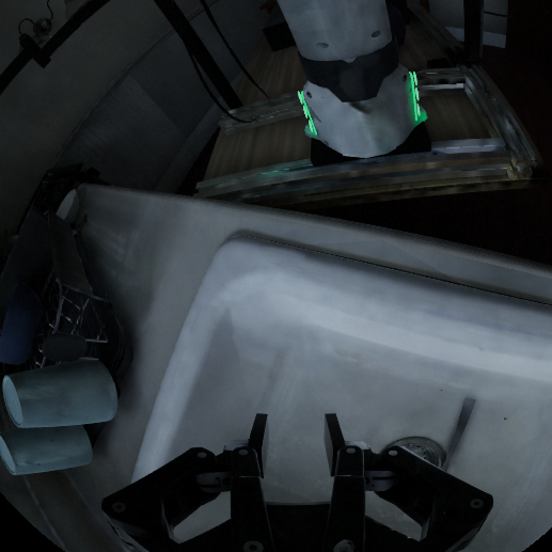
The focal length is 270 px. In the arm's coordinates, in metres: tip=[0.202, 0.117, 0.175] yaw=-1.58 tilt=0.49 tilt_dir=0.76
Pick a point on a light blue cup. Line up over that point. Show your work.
Light blue cup: at (89, 392)
Spot straight below the gripper: (354, 387)
Offset right in the image ≈ -0.241 m
Offset up in the image ≈ -0.021 m
Image right, in the arm's axes = (cos(yaw), sin(yaw)) = (cos(-1.58), sin(-1.58)) = (-0.009, -1.000)
Image up, in the arm's axes = (-sin(yaw), cos(yaw)) = (1.000, -0.009)
Move = offset right × image right + offset up × image up = -0.241 × (-0.009, -1.000) + (-0.021) × (1.000, -0.009) = (-0.019, 0.241) m
Target = tip + move = (0.202, 0.117) + (-0.019, 0.241) = (0.183, 0.358) m
Length of the move = √((-0.019)² + 0.241²) = 0.242 m
Already lined up (within 0.02 m)? 0.242 ≥ 0.02, so no
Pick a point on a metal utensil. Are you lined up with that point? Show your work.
Metal utensil: at (463, 415)
Spot straight below the gripper: (354, 387)
Offset right in the image ≈ 0.166 m
Offset up in the image ≈ -0.065 m
Image right, in the arm's axes = (cos(yaw), sin(yaw)) = (cos(-1.58), sin(-1.58)) = (-0.009, -1.000)
Image up, in the arm's axes = (-sin(yaw), cos(yaw)) = (1.000, -0.009)
Move = offset right × image right + offset up × image up = 0.166 × (-0.009, -1.000) + (-0.065) × (1.000, -0.009) = (-0.066, -0.165) m
Target = tip + move = (0.202, 0.117) + (-0.066, -0.165) = (0.136, -0.048) m
Length of the move = √((-0.066)² + (-0.165)²) = 0.178 m
Lined up (within 0.02 m)? 0.178 ≥ 0.02, so no
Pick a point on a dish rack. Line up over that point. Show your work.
Dish rack: at (64, 344)
Spot straight below the gripper: (354, 387)
Offset right in the image ≈ -0.241 m
Offset up in the image ≈ 0.028 m
Image right, in the arm's axes = (cos(yaw), sin(yaw)) = (cos(-1.58), sin(-1.58)) = (-0.009, -1.000)
Image up, in the arm's axes = (-sin(yaw), cos(yaw)) = (1.000, -0.009)
Move = offset right × image right + offset up × image up = -0.241 × (-0.009, -1.000) + 0.028 × (1.000, -0.009) = (0.030, 0.241) m
Target = tip + move = (0.202, 0.117) + (0.030, 0.241) = (0.232, 0.358) m
Length of the move = √(0.030² + 0.241²) = 0.243 m
Already lined up (within 0.02 m)? 0.243 ≥ 0.02, so no
